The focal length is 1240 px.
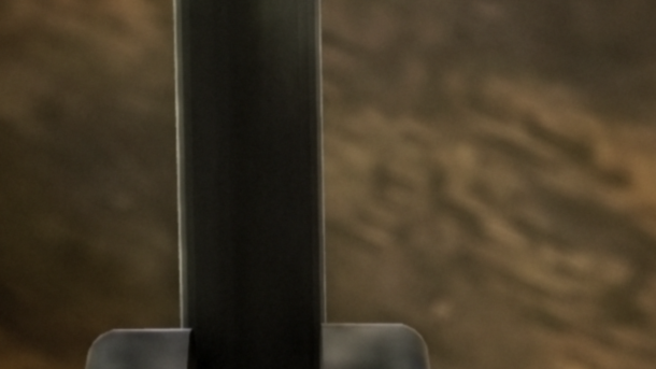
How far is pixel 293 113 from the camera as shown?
0.081 m

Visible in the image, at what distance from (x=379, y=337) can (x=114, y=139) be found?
9.3 cm

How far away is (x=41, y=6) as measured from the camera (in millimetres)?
161

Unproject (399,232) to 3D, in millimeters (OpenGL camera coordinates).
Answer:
(9, -6, -162)

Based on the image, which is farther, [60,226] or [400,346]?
[60,226]

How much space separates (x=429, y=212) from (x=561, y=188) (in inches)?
0.68

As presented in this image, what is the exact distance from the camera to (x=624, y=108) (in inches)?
6.35

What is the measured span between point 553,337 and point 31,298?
6.8 cm

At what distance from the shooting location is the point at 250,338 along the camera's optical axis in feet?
0.263

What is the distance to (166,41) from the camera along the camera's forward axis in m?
0.161

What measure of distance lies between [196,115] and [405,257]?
0.276 ft

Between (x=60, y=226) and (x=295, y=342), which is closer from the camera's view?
(x=295, y=342)

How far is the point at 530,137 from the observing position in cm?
16.1

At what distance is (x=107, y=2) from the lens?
0.529ft

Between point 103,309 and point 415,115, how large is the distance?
48mm

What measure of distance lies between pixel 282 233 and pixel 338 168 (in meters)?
0.081

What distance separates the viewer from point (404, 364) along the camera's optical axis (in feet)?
0.241

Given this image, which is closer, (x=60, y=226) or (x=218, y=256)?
(x=218, y=256)

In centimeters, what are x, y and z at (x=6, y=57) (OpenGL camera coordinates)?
(-4.2, 1.7, -16.1)

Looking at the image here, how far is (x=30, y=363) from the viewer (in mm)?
163

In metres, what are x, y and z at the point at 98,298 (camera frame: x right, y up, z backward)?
(-0.030, -0.015, -0.162)
